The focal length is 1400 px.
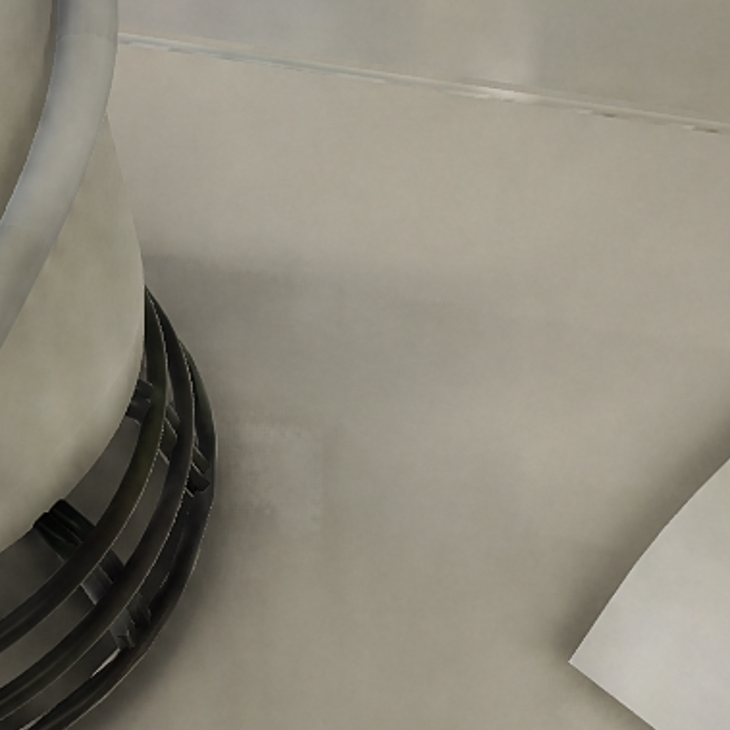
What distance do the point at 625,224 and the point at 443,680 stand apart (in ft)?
0.48

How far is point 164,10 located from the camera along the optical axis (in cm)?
43.0

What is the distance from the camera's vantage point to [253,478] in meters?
0.34

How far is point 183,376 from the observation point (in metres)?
0.33

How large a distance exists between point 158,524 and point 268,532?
0.03 metres

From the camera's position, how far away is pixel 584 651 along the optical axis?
29.1 cm

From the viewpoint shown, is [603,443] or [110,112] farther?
[110,112]

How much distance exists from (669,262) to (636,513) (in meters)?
0.08

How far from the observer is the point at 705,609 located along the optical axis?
28.8 centimetres

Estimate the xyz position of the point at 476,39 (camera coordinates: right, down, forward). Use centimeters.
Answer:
(3.3, -9.5, 41.1)

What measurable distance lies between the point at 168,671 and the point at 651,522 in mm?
116

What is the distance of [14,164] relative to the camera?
223 mm

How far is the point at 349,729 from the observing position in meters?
0.30

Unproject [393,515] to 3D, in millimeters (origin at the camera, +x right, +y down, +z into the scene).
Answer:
(7, 35, 329)

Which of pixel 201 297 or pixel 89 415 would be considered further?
pixel 201 297

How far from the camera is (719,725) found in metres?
0.28

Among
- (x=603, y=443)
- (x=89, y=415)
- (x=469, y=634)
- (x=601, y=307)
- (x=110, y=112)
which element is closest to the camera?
(x=89, y=415)
